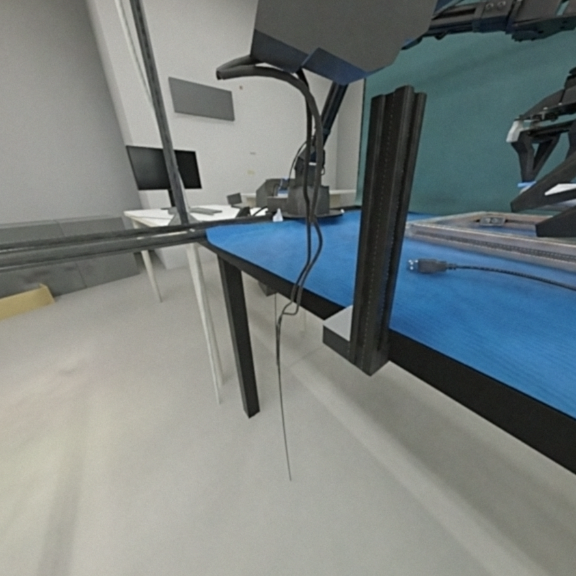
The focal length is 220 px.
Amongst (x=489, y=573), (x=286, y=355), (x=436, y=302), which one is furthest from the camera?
(x=286, y=355)

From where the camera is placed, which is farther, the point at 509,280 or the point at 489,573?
the point at 489,573

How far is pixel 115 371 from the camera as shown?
117.3cm

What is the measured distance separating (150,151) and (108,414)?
1480 mm

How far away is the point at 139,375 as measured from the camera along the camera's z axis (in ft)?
3.749

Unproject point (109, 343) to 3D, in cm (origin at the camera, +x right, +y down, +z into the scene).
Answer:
(-106.8, 32.1, 138.5)

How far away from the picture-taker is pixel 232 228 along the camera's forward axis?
49.1 centimetres

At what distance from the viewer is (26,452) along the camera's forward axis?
84.8 centimetres

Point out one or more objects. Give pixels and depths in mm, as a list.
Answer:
- black usb cable [422, 263]: 248 mm
- hanging cable [241, 64]: 78 mm

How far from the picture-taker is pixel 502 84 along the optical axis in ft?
1.655

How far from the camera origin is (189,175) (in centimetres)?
158.8

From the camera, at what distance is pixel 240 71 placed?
0.079 meters

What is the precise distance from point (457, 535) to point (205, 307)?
980mm

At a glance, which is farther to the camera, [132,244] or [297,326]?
[297,326]

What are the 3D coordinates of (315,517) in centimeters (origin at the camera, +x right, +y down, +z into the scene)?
(8.0, 61.9, 63.4)

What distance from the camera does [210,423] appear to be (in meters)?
0.894

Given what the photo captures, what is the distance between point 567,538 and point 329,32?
1.104m

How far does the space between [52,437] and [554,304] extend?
1.415 m
